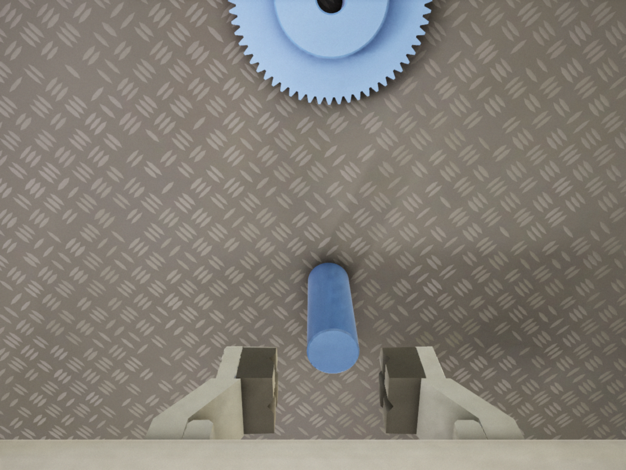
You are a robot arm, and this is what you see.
The off-center distance of the blue peg from the gripper centerline is 0.1 centimetres to the right.
Lining up the fingers on the large blue gear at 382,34 means moving them 1.7 centimetres to the right and 9.1 centimetres up.
To be in line with the point at 362,411, the fingertips should slide 1.7 centimetres to the right.
In the wrist camera view, aligning the jaws with the point at 63,417 takes a move of 11.5 centimetres to the left and 6.6 centimetres down.
The gripper is lined up with the point at 541,130 once it moves 7.7 centimetres to the right and 6.0 centimetres up.
In the pointing direction, the distance still to close between the jaws and the large blue gear is 4.4 centimetres.
Viewed through the wrist-mounted camera, the blue peg is displaced vertically from the gripper's boresight by 0.9 centimetres up.
